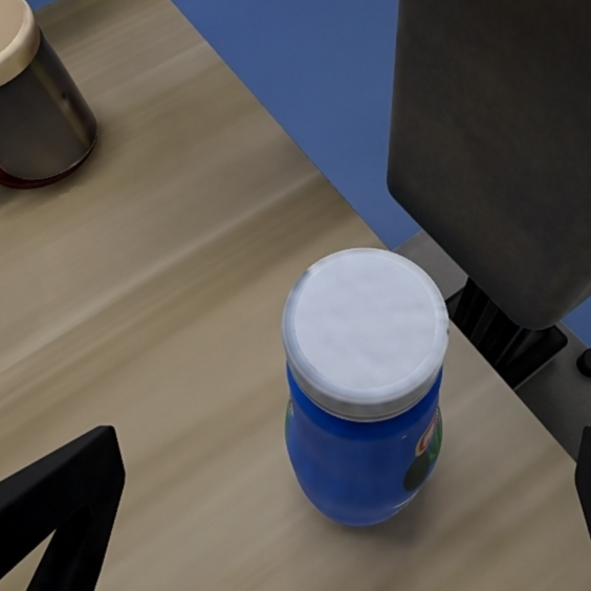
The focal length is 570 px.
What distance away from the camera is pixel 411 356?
13.4 centimetres

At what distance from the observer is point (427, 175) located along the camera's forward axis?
1.197 feet

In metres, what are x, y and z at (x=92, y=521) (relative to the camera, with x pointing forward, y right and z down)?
(0.106, -0.036, 0.040)

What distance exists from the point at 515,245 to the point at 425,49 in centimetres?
12.2

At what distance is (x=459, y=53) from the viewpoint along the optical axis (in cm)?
26.5

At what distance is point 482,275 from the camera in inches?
15.00

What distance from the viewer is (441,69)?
11.18 inches

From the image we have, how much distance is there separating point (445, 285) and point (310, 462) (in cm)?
77.2

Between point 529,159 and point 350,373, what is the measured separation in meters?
0.19

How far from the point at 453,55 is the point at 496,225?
10.6 centimetres

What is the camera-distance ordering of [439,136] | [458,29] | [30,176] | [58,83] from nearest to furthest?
1. [458,29]
2. [439,136]
3. [58,83]
4. [30,176]

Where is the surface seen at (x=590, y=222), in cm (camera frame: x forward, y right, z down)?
(25.9, 13.9, -3.4)

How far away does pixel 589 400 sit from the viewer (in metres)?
0.85

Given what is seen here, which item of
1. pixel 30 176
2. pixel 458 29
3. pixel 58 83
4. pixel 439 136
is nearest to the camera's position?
pixel 458 29

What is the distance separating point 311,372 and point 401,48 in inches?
9.28

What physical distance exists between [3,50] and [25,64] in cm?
1.6

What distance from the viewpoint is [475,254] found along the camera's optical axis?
0.37 meters

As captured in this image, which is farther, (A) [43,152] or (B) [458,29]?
(A) [43,152]

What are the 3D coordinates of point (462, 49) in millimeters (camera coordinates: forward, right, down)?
(261, 80, -117)

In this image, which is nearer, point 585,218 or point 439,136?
point 585,218

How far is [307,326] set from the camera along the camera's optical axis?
14.0 cm

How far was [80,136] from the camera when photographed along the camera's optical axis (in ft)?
1.41
